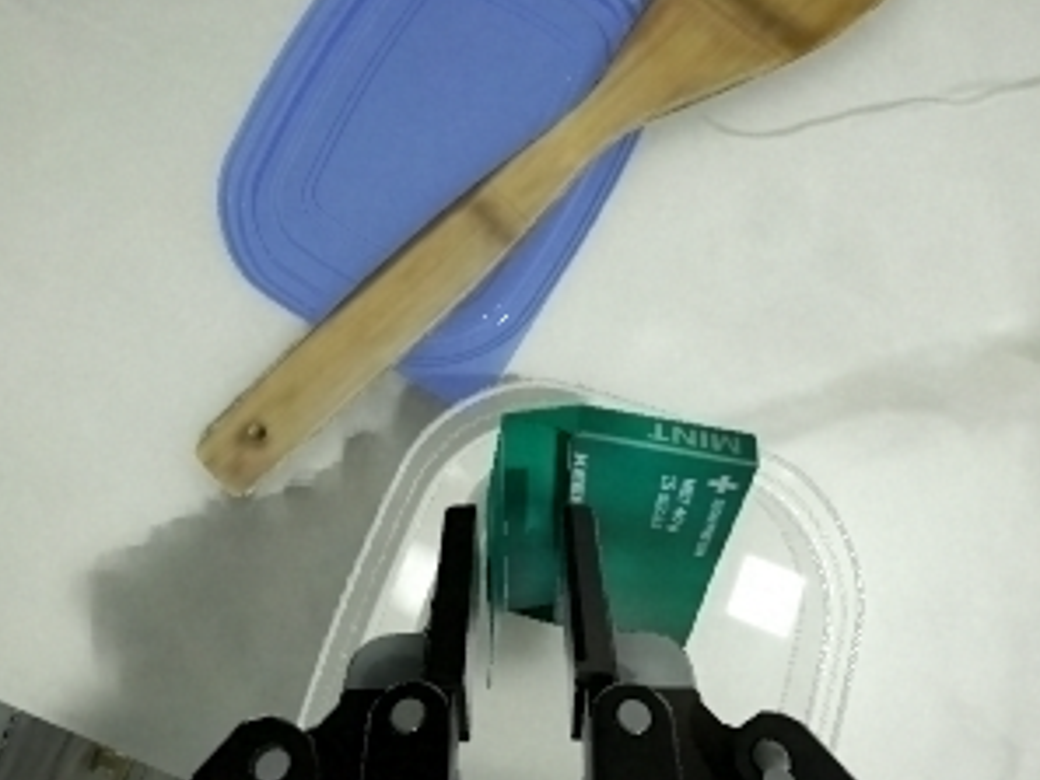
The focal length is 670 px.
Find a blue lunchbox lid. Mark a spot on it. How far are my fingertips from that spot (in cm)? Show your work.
Where the fingertips would meet: pixel (520, 540), depth ≈ 13.7 cm
Blue lunchbox lid: pixel (351, 166), depth ≈ 22.4 cm
Forward = object depth - fingertip depth = 22.4 - 13.7 = 8.7 cm
Right of the fingertips ≈ -5.7 cm
Down from the fingertips ≈ -10.7 cm
Distance = √(forward² + right² + down²) = √(8.7² + (-5.7)² + (-10.7)²) = 14.9 cm
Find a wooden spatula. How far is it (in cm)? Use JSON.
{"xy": [695, 33], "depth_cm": 21.9}
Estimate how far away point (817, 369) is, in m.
0.225
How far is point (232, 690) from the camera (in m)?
0.217
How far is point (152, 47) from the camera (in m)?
0.238
